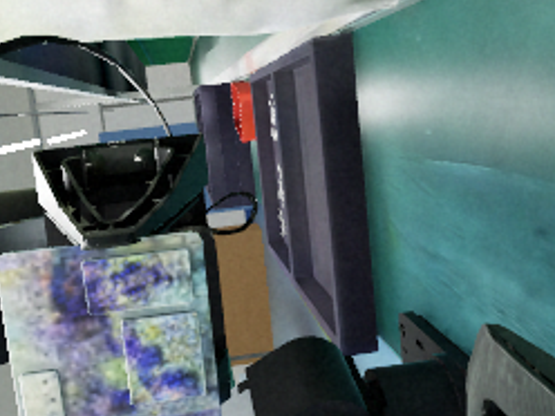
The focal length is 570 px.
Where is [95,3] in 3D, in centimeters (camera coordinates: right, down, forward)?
(-11.7, -13.1, 34.9)

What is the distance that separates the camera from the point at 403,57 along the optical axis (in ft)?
1.59

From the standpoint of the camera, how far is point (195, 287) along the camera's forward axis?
0.16 metres

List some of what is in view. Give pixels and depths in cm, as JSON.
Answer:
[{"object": "dark shallow tray", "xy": [332, 211], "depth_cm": 63.0}, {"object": "circuit board", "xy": [79, 401], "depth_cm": 16.3}]

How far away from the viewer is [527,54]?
323 mm

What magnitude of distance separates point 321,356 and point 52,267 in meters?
0.29

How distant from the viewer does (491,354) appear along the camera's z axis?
96 mm

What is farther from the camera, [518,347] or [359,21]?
[359,21]

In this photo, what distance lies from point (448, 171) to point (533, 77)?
0.12 meters

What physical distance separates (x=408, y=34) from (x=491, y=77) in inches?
4.96

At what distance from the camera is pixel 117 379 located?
0.537ft

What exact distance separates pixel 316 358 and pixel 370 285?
0.25 m

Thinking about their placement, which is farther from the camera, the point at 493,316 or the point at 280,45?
the point at 280,45

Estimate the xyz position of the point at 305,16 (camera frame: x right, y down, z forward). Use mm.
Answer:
(18, -132, 390)

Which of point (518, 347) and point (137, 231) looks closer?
point (518, 347)

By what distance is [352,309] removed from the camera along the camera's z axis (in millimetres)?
652

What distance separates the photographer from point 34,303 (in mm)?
155

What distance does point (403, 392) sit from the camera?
41.5cm
